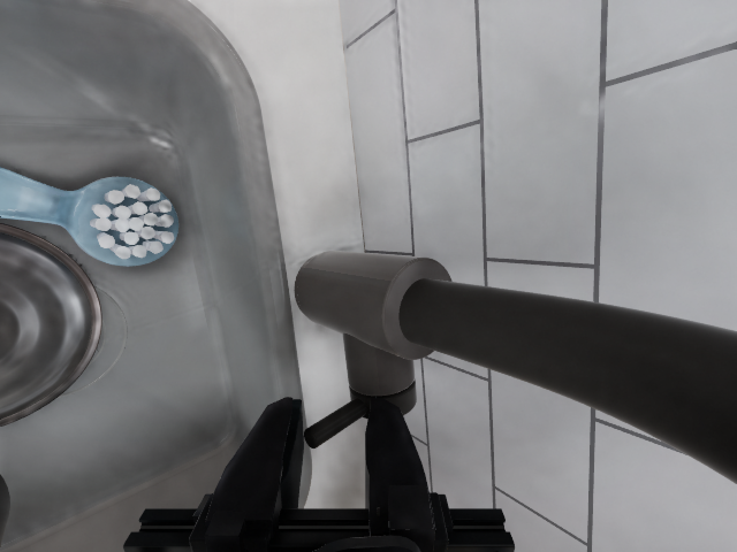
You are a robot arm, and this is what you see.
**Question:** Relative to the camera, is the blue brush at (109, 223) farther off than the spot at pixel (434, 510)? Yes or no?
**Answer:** Yes.

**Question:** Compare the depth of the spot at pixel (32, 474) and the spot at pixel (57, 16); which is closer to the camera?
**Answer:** spot at pixel (57, 16)

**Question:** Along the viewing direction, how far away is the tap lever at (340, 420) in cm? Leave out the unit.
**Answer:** 13.5

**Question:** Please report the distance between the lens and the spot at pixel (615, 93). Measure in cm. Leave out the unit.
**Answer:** 9.3

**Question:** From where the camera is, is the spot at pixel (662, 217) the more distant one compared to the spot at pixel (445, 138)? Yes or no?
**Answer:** No.

